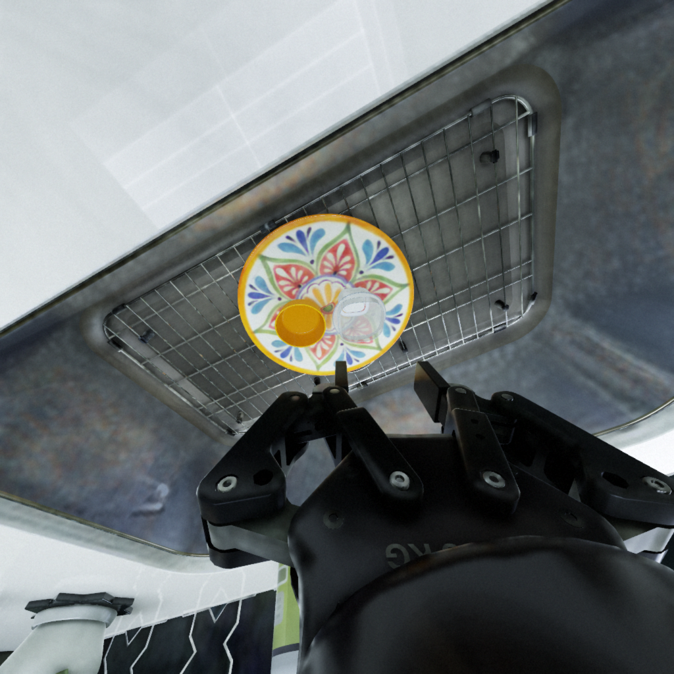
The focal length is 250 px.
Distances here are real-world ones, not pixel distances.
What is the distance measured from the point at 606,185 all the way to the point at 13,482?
717mm

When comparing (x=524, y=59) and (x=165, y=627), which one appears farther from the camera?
(x=165, y=627)

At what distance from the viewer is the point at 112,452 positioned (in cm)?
35.7

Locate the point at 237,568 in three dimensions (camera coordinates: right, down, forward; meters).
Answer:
(-0.157, 0.364, 0.391)

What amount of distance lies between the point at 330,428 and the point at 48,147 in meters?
0.166

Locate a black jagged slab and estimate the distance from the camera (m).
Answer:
[97,600], 0.377 m

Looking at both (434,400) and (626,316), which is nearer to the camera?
(434,400)

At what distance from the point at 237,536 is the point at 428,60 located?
0.179 m

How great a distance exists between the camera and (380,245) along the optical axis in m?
0.334

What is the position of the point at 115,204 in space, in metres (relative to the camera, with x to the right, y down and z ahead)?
(-0.101, -0.061, 0.113)

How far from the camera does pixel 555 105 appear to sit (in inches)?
10.98

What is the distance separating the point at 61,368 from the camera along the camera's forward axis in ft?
1.107

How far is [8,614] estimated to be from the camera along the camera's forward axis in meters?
0.394

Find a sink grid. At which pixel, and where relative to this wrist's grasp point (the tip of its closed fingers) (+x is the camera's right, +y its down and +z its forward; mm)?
[485,159], offset (160, -250, 148)

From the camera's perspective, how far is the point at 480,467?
7.1 cm

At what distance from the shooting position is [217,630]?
0.456m

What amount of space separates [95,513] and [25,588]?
7.00 inches

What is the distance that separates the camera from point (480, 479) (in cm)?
6.7

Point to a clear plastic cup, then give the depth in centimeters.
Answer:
(352, 300), 32.2 centimeters

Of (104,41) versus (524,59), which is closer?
(104,41)
